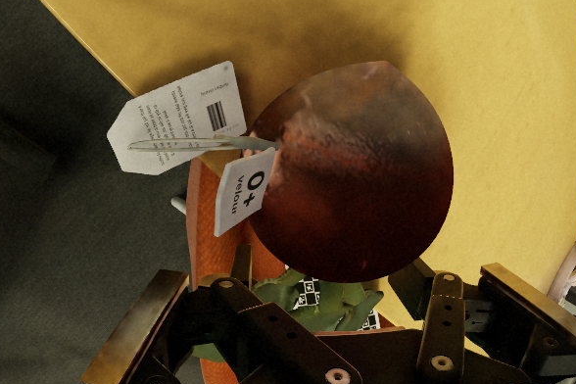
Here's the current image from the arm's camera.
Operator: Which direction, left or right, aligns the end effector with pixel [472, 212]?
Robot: right
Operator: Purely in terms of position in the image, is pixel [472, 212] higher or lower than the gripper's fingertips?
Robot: higher
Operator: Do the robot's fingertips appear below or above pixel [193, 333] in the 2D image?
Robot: above
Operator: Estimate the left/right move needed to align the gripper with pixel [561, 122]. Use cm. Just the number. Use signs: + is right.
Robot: 33.6
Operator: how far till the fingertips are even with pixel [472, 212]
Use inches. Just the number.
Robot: 3.1
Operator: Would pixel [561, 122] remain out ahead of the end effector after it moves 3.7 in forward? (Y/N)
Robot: Y
